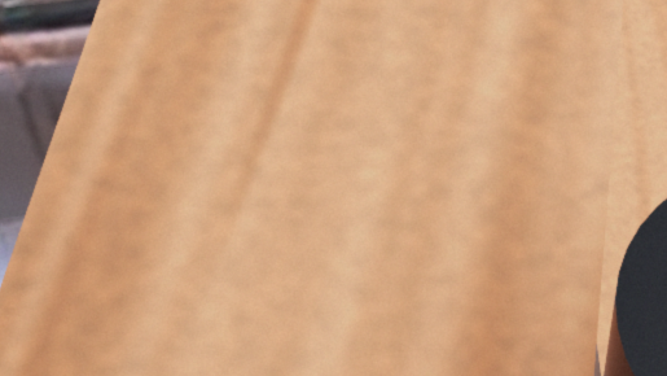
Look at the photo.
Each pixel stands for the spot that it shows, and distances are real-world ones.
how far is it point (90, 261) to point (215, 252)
0.009 meters
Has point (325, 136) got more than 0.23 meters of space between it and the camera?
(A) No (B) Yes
A
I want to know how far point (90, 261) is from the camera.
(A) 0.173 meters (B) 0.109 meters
B
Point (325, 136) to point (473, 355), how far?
0.021 meters
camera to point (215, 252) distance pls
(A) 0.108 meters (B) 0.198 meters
A
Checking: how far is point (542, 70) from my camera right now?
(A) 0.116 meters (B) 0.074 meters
A
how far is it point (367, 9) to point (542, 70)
0.015 meters
